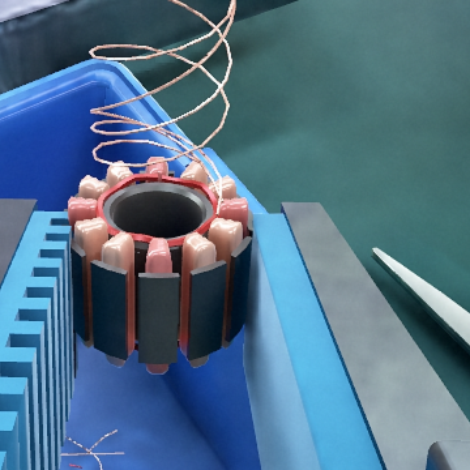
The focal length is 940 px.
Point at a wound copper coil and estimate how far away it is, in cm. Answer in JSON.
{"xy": [149, 247], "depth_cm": 7.9}
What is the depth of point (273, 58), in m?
0.294
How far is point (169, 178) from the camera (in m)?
0.088
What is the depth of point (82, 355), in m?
0.225
